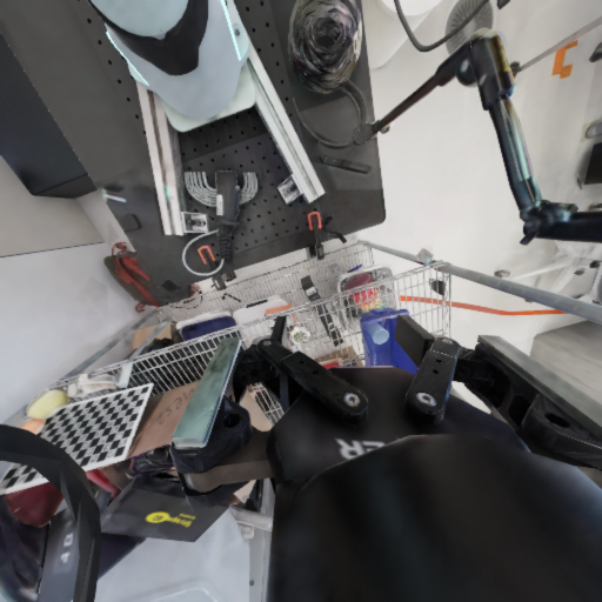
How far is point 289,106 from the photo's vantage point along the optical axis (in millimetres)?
391

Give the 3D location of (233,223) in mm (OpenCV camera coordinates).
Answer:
(-144, -164, 425)

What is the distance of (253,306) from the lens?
1032mm

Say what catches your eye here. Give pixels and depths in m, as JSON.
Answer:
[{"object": "checkered calibration board", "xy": [107, 419], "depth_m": 0.567}]

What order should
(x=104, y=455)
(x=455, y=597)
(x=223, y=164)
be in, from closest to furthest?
(x=455, y=597) → (x=223, y=164) → (x=104, y=455)

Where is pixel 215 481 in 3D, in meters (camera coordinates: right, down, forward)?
(-0.027, 0.057, 0.063)

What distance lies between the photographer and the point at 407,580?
25 millimetres

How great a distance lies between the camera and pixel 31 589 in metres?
0.472

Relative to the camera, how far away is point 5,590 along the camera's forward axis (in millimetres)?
431

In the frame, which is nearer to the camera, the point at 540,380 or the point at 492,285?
the point at 540,380

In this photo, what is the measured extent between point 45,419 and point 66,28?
0.920 metres

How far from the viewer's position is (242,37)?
301 mm

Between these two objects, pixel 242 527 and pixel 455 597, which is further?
pixel 242 527

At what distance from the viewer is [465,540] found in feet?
0.086

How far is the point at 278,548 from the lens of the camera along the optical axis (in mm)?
41

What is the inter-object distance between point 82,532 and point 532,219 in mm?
393

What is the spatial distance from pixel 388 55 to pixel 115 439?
1710 mm

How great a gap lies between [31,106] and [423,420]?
1469 mm
